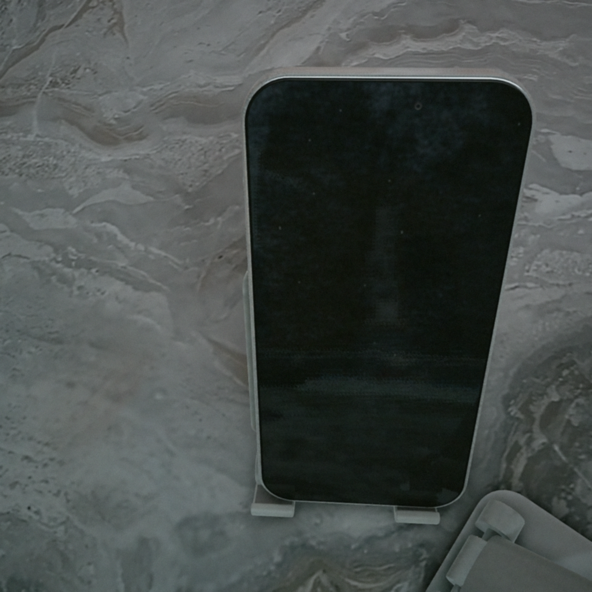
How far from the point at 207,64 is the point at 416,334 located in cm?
21.7

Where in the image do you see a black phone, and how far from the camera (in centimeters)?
(371, 190), 16.2 centimeters

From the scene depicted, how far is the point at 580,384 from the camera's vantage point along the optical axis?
0.820ft

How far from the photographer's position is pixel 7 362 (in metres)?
0.266

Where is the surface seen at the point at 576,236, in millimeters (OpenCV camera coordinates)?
(124, -26, 279)

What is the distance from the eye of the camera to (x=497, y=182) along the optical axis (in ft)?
0.520

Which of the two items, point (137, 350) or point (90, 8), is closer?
point (137, 350)

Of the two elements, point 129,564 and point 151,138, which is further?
point 151,138

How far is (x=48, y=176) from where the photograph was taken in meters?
0.307

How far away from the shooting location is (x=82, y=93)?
32.9cm

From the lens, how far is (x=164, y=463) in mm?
245

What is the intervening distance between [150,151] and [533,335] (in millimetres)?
197

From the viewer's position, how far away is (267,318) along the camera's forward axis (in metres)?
0.185

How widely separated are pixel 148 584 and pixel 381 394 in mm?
112

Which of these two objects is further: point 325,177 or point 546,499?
point 546,499

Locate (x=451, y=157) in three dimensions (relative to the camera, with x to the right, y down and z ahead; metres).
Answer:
(0.038, -0.034, 0.156)

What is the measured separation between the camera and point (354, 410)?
20.0cm

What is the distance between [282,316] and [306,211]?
0.111 ft
